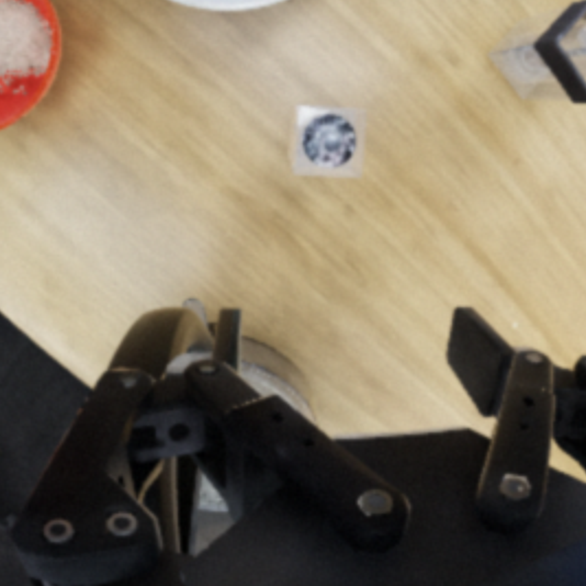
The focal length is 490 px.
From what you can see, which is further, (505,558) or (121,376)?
(121,376)

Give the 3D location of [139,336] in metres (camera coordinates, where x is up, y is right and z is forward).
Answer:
(-0.021, -0.071, 0.218)

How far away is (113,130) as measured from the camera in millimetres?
308

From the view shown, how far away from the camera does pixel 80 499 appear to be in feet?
0.24

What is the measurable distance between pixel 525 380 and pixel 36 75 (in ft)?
1.12

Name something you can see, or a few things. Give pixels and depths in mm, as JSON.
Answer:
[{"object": "small clear container", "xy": [336, 148], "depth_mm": 232}]

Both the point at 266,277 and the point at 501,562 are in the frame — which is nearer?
the point at 501,562

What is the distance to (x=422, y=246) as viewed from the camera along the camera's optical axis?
35.2 centimetres

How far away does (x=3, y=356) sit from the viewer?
1.25 meters

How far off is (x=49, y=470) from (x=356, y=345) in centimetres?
31.6

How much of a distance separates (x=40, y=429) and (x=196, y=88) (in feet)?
4.58

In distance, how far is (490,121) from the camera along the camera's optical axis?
31.9 cm

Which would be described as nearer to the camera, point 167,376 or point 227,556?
point 227,556

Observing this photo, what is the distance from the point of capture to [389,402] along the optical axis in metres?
0.40

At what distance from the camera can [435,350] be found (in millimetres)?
385

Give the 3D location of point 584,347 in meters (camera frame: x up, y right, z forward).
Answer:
(-0.058, 0.271, 0.397)

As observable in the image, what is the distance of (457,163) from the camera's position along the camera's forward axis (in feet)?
1.08

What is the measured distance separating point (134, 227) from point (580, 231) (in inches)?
13.92
